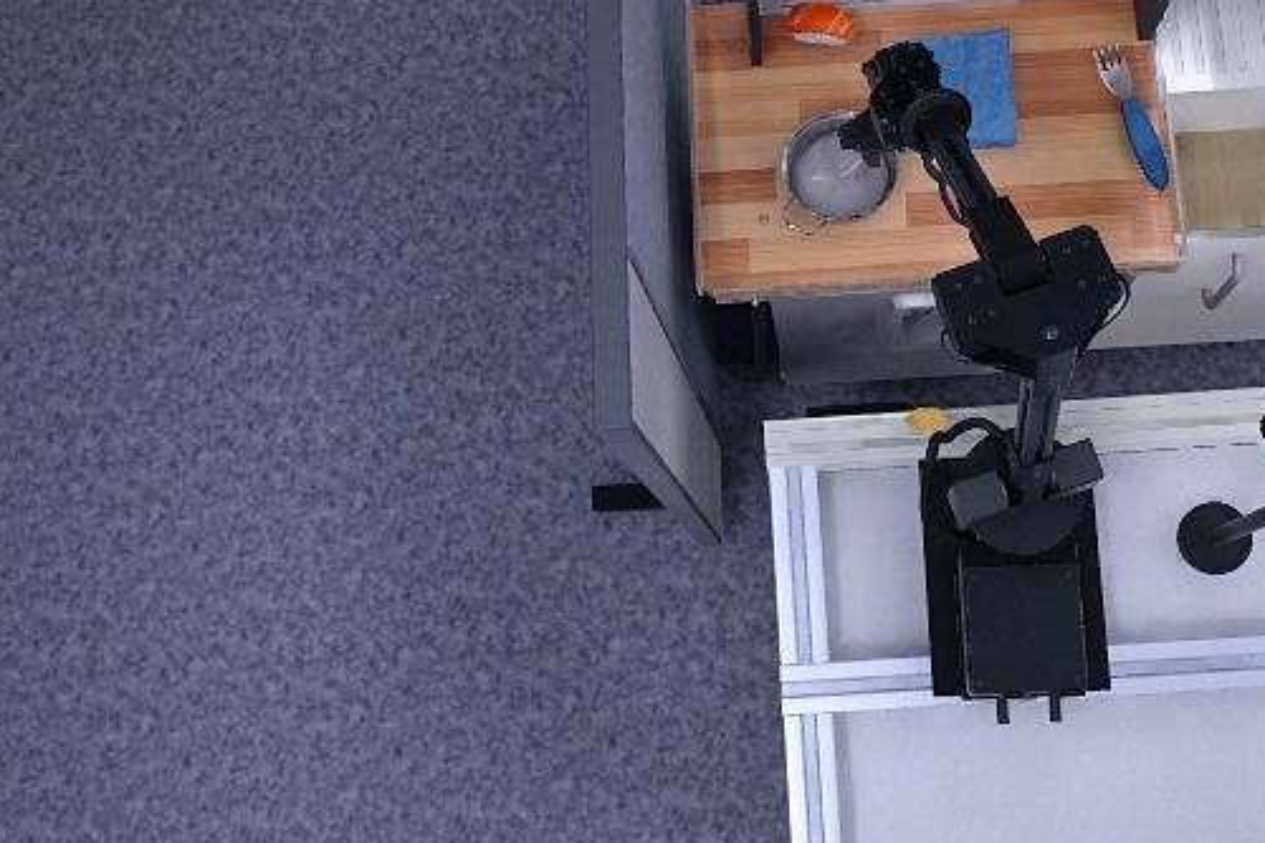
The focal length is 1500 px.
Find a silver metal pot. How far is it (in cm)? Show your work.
Pixel: (843, 188)
Endpoints: (781, 173), (897, 173)
Size in pixels = 897 − 781 = 116 px
Physical size ≈ 10.0 cm
Depth = focal length × physical size ÷ size in pixels = 1500 × 10.0 ÷ 116 = 129.3 cm
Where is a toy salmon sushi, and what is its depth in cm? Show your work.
Pixel: (813, 16)
Endpoints: (786, 24), (857, 24)
Size in pixels = 857 − 786 = 71 px
Physical size ≈ 6.1 cm
Depth = focal length × physical size ÷ size in pixels = 1500 × 6.1 ÷ 71 = 128.9 cm
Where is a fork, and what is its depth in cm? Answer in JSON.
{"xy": [1122, 89], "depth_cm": 129.7}
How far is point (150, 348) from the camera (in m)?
1.844
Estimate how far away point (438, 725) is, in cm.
172.5
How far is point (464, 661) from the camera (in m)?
1.740
